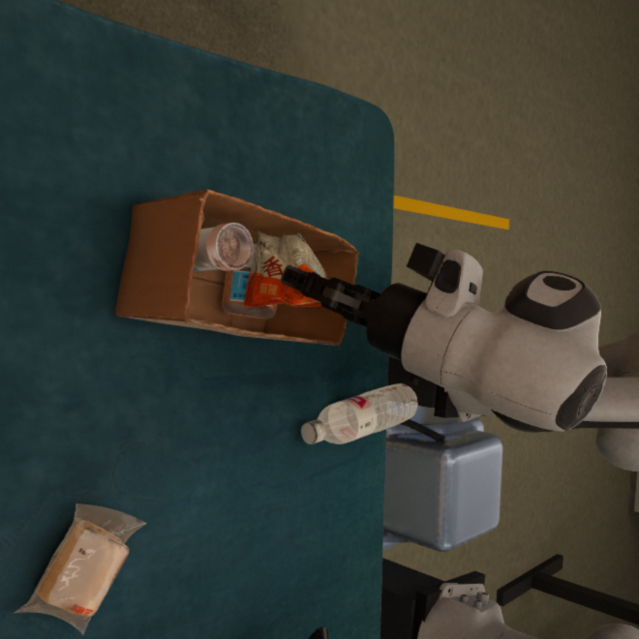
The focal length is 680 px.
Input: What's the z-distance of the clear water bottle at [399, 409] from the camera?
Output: That's 1.046 m.
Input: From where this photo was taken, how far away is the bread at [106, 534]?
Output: Around 0.725 m.
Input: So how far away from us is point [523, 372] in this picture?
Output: Estimated at 0.599 m.
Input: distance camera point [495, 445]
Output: It's 1.331 m away.
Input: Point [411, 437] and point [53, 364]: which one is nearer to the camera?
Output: Closer: point [53, 364]
